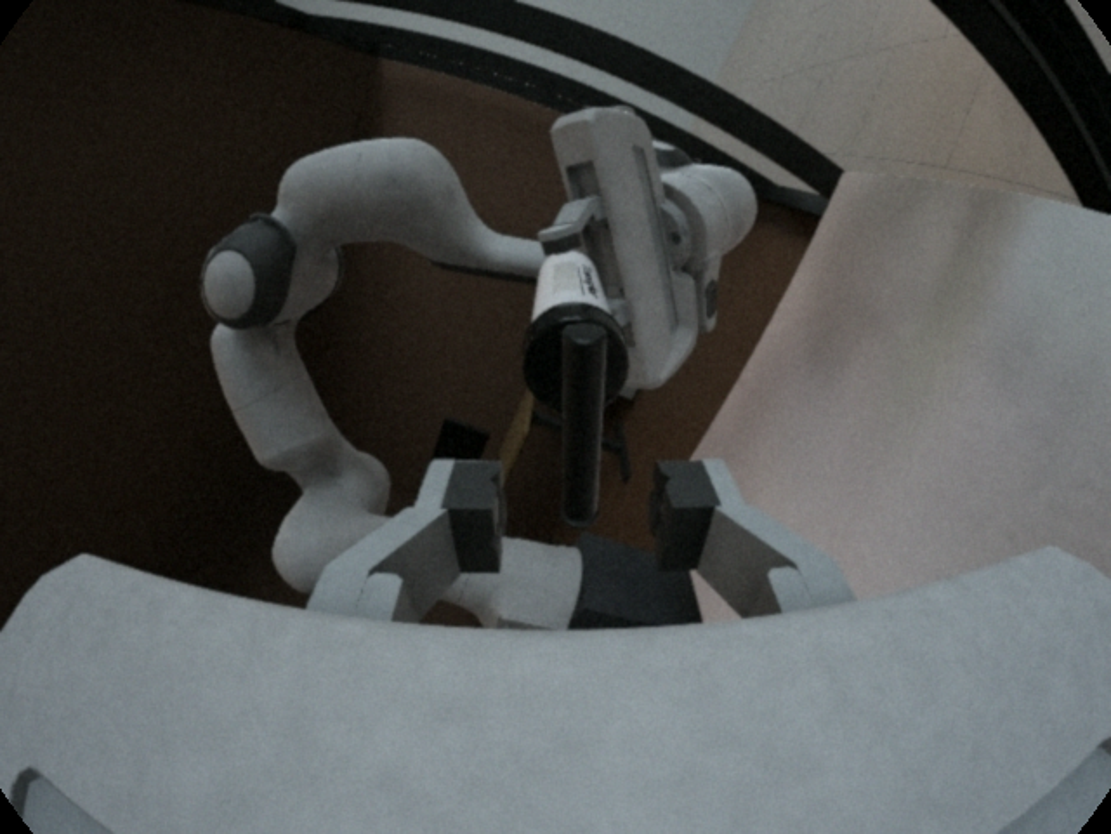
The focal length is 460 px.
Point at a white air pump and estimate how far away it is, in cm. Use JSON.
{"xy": [582, 325], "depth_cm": 11.4}
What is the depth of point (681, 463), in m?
0.091
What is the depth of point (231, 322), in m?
0.366
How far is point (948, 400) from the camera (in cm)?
22.6
